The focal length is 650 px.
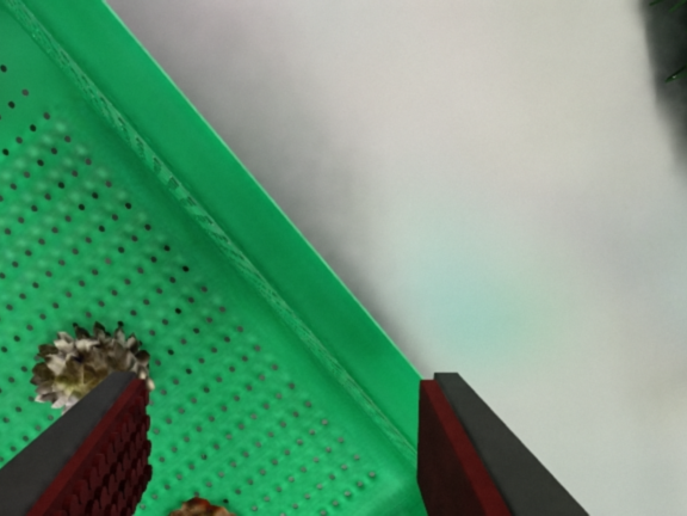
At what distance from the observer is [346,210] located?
0.280 metres

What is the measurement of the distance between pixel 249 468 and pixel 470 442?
21.6 cm

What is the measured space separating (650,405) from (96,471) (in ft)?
0.958

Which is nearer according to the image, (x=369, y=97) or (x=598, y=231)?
(x=369, y=97)

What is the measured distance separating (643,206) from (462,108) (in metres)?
0.095

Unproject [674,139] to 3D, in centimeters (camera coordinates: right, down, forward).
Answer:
(14.5, -5.2, 29.3)

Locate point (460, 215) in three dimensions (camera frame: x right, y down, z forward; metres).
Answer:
(0.051, -0.019, 0.287)

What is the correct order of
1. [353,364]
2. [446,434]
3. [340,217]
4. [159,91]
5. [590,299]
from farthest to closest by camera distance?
[590,299]
[340,217]
[353,364]
[159,91]
[446,434]

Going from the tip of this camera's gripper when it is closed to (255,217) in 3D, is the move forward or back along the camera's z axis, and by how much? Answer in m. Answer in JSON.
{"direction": "forward", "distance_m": 0.041}

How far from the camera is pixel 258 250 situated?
17.1cm

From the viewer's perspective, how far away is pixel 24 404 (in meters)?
0.274

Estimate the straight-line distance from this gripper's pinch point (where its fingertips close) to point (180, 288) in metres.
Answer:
0.157

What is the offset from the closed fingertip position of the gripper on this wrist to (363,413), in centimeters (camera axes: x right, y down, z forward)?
(2.0, 3.7, 16.5)

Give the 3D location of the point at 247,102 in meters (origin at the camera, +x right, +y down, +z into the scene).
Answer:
(-0.040, -0.064, 0.266)

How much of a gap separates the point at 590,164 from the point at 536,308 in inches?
2.68

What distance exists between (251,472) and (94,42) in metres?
0.206

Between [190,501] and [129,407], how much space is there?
0.200 m

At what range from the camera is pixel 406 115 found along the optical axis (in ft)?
0.903

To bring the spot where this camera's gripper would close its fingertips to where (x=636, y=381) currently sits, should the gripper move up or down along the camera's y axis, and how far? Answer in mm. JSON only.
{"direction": "down", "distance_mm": 25}

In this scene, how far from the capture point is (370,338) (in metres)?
0.180

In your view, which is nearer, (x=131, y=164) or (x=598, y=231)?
(x=131, y=164)

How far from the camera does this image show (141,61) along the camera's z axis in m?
0.157

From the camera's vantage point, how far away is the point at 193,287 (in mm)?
274

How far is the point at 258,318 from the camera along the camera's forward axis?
0.919ft

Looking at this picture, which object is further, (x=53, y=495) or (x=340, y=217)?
(x=340, y=217)

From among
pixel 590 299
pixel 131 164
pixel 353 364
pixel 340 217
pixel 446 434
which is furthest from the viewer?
pixel 590 299

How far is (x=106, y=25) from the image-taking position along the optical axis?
154 millimetres
